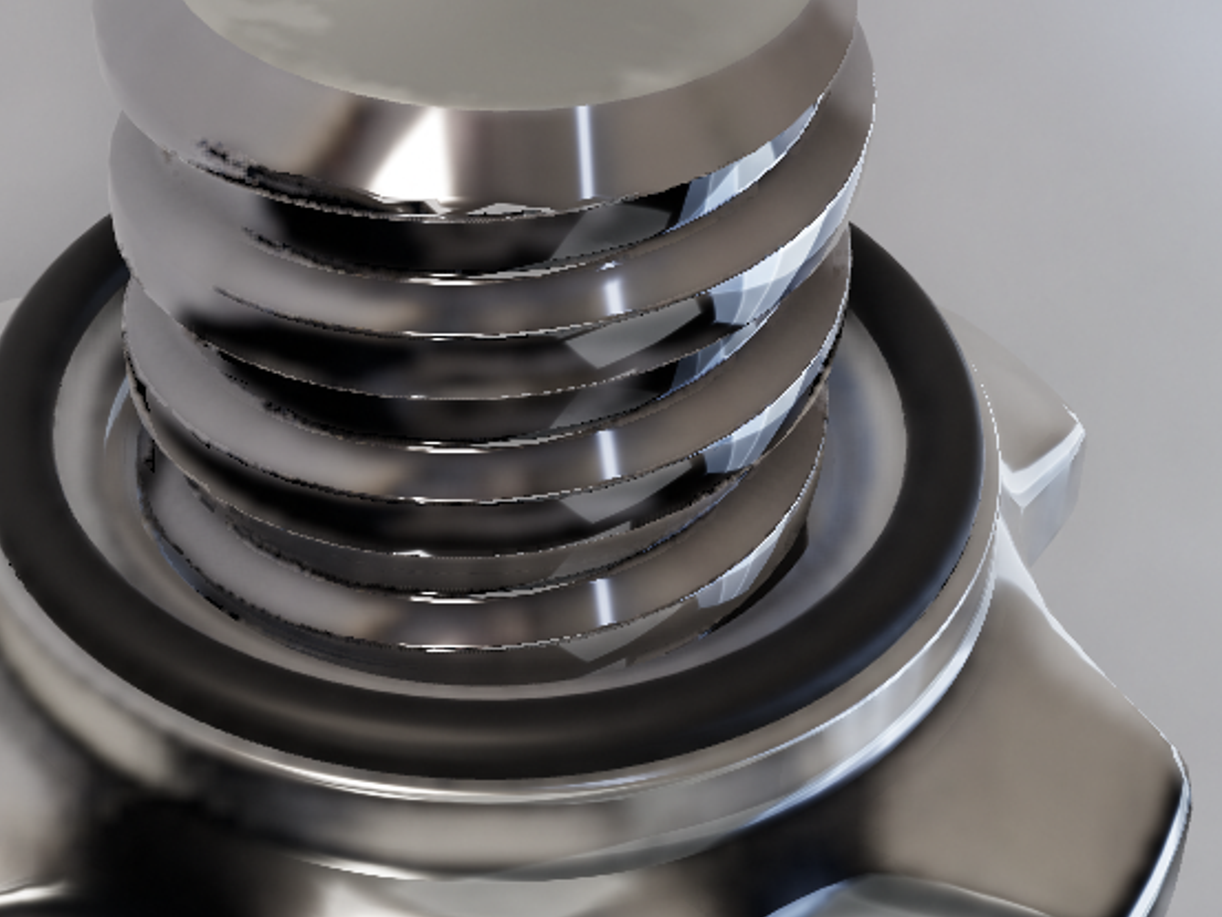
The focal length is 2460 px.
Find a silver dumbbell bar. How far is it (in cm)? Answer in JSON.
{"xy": [577, 323], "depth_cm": 7.0}
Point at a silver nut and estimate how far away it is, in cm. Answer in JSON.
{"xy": [184, 873], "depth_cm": 7.8}
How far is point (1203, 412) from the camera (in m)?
0.20
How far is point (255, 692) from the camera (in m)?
0.07
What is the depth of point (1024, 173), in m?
0.17
